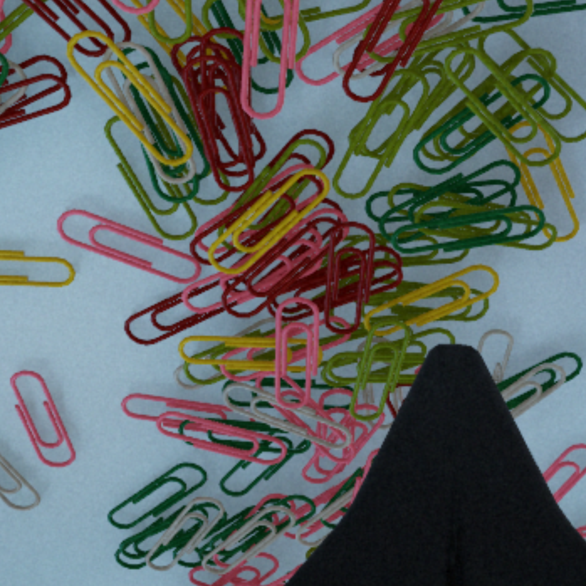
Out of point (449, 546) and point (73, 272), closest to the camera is point (449, 546).
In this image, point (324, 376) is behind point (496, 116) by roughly 0.038m.
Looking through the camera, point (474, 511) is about 0.078m away.
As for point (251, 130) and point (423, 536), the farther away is point (251, 130).
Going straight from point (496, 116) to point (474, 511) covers 0.118m.
